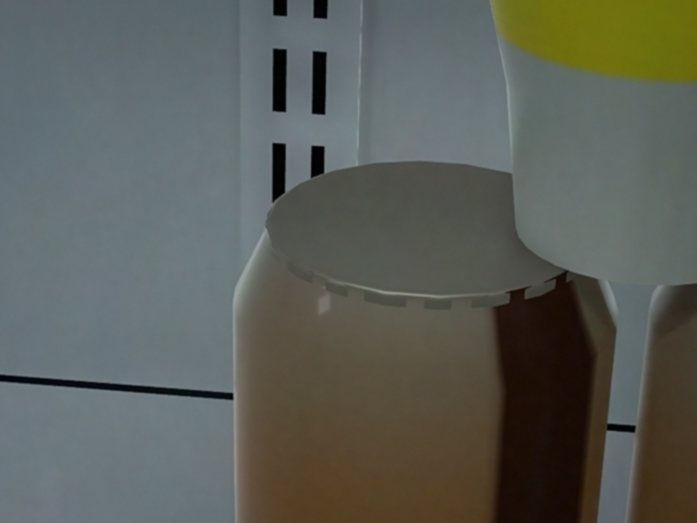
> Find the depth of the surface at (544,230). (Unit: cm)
27.4 cm
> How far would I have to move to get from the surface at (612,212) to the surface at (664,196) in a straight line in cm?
0.8 cm
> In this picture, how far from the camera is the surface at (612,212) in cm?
26.4 cm
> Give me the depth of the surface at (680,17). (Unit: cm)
24.3 cm
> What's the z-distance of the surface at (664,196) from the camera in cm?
26.1 cm
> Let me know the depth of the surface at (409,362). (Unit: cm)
26.7 cm
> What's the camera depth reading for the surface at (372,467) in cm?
27.4 cm
